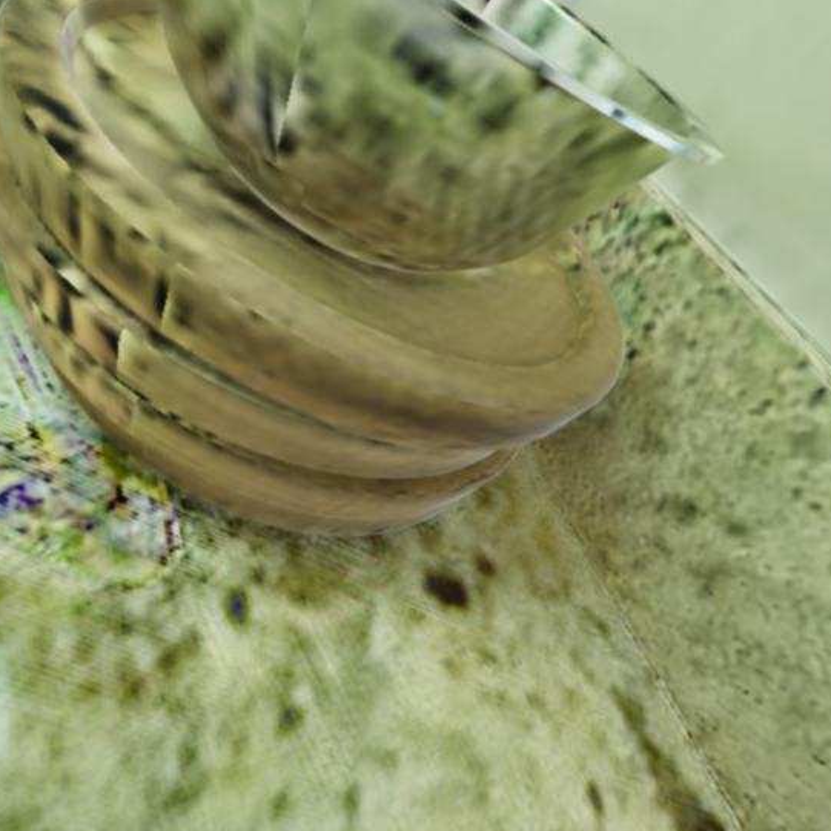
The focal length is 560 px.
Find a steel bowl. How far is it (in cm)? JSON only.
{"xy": [369, 69], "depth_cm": 8.5}
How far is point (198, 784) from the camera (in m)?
0.124
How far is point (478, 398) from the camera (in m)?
0.117
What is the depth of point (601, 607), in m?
0.219
